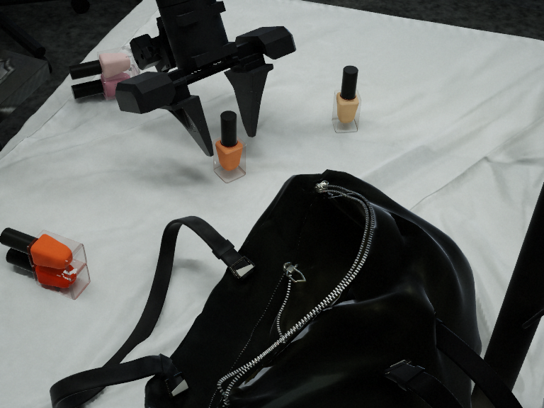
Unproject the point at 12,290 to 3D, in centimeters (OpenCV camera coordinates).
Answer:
(-24.2, 8.1, 74.1)

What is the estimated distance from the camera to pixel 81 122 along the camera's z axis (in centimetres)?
92.7

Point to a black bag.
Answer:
(270,302)

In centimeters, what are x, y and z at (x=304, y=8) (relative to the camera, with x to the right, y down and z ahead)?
(4.7, -27.6, 112.1)

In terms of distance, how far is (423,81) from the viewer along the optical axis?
3.282ft

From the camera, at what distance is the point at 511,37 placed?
107.8cm

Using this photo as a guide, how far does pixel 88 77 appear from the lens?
99.2 centimetres

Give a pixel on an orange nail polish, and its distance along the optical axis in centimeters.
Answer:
(41, 256), 70.8 centimeters

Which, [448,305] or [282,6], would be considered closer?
[448,305]

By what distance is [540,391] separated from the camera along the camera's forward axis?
2.200 feet

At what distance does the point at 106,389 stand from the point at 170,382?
117 millimetres

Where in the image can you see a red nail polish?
[52, 283]

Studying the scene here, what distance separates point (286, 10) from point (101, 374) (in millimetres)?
692

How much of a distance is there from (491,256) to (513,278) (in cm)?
24.0

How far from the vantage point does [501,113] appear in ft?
3.134

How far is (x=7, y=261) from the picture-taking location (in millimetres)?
752

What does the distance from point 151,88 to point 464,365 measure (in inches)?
15.55

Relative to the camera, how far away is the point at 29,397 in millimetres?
663

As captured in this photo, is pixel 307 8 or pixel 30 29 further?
pixel 30 29

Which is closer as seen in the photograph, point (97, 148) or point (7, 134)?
point (97, 148)
